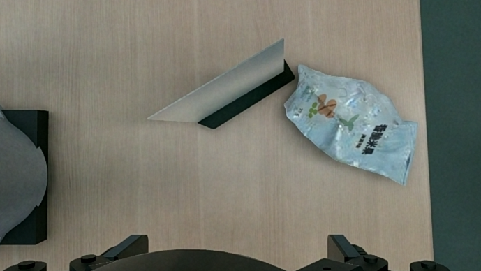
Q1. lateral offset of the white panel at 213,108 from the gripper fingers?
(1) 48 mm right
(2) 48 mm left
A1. (2)

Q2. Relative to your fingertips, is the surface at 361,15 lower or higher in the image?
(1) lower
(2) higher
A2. (2)

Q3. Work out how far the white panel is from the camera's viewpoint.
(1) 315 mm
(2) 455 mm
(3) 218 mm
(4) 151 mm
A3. (2)

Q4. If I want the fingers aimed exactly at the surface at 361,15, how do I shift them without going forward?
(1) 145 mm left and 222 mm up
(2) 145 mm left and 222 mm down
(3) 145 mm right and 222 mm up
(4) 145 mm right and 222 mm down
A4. (3)

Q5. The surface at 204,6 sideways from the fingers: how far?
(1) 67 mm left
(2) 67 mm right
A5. (1)

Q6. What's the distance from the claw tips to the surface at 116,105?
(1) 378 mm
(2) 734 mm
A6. (1)

